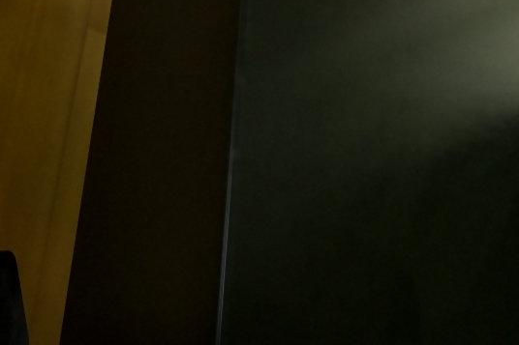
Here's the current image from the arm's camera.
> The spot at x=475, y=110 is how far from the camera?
0.206 meters
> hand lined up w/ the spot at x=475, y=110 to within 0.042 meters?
No
